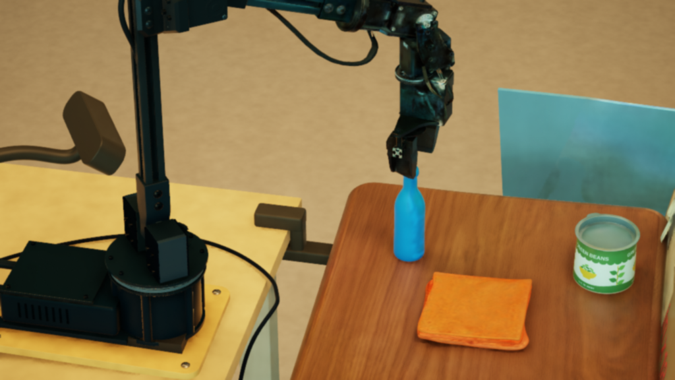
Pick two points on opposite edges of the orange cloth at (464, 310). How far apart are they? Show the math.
True span ≈ 10.2 cm
Opposite edges: (423, 307), (525, 315)
Span in pixels = sqrt((525 - 423)^2 + (315 - 307)^2) = 102 px
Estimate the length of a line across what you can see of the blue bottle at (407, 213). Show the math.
True span ≈ 3.2 cm
Opposite edges: (394, 213), (425, 214)
Span in pixels = sqrt((425 - 394)^2 + (214 - 213)^2) = 31 px
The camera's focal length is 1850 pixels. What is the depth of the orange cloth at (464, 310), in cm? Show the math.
Distance = focal length * true span / span in pixels = 1850 * 10.2 / 102 = 185.0 cm
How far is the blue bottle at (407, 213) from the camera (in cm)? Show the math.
Distance = focal length * true span / span in pixels = 1850 * 3.2 / 31 = 191.0 cm
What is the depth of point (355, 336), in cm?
183.1
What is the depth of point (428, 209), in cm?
201.5
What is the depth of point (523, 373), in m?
1.781
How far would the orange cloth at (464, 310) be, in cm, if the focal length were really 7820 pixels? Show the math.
Distance = focal length * true span / span in pixels = 7820 * 10.2 / 102 = 782.0 cm
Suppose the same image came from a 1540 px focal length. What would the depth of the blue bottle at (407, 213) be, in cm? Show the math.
Distance = focal length * true span / span in pixels = 1540 * 3.2 / 31 = 159.0 cm
